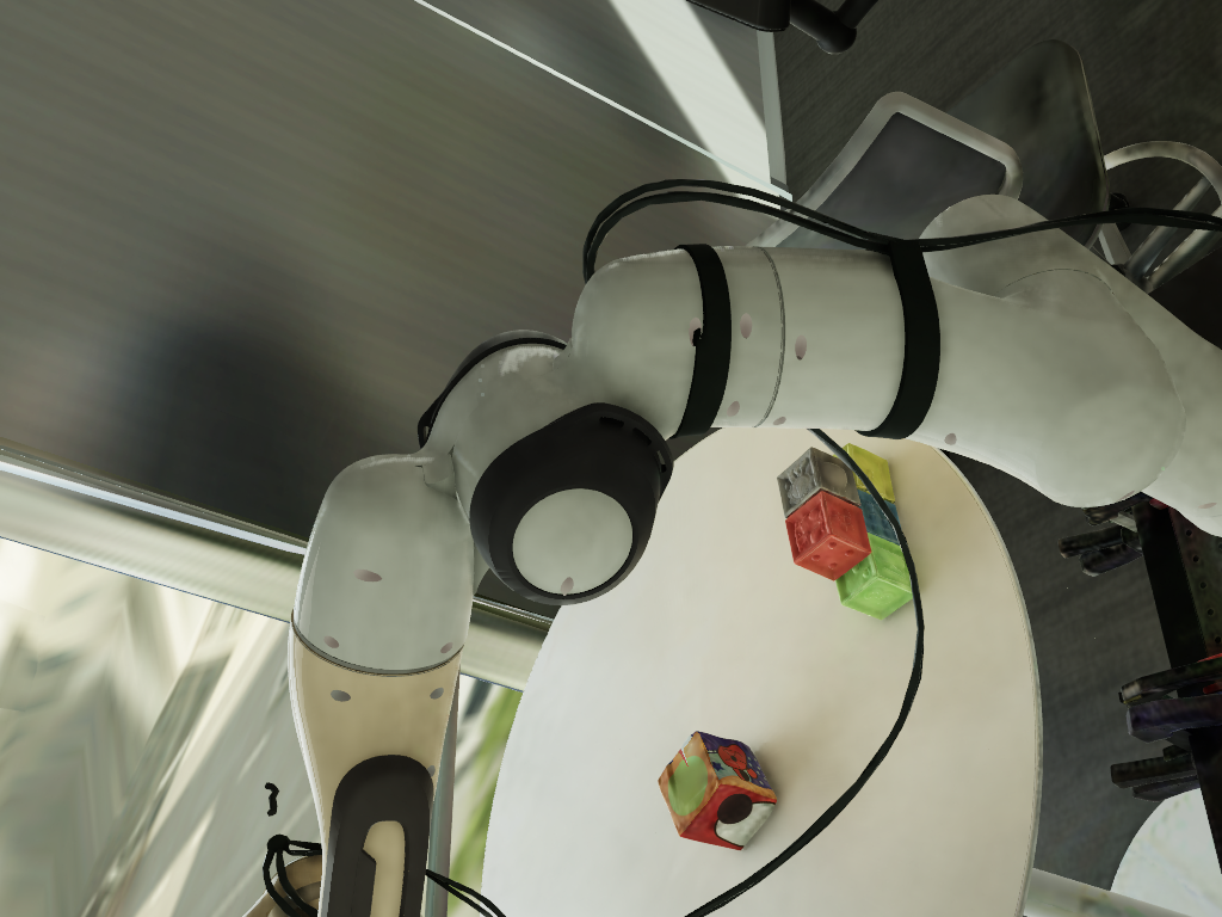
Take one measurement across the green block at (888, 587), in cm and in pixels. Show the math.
Actual size ~ 6.1 cm
Edges: (855, 565), (908, 600)
Size in the image = sqrt((908 - 855)**2 + (600 - 565)**2) = 64 px
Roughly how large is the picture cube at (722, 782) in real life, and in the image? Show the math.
Actual size ~ 12.1 cm
Edges: (682, 837), (750, 747)
Size in the image = sqrt((750 - 682)**2 + (837 - 747)**2) = 113 px
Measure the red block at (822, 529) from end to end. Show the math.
Actual size ~ 7.6 cm
Edges: (803, 505), (852, 567)
Size in the image = sqrt((852 - 803)**2 + (567 - 505)**2) = 79 px
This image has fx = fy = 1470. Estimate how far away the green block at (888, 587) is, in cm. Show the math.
Distance from the camera = focal length * actual size / size in the image = 1470 * 6.1 / 64 = 140.1 cm
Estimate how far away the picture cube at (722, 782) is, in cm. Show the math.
Distance from the camera = focal length * actual size / size in the image = 1470 * 12.1 / 113 = 157.4 cm
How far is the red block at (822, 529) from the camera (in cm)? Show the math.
Distance from the camera = focal length * actual size / size in the image = 1470 * 7.6 / 79 = 141.4 cm
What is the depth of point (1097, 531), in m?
1.400
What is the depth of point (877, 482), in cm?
148.9
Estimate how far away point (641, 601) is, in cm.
181.6
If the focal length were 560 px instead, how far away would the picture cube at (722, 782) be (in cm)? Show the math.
Distance from the camera = focal length * actual size / size in the image = 560 * 12.1 / 113 = 60.0 cm
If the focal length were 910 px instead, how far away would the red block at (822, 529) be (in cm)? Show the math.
Distance from the camera = focal length * actual size / size in the image = 910 * 7.6 / 79 = 87.5 cm
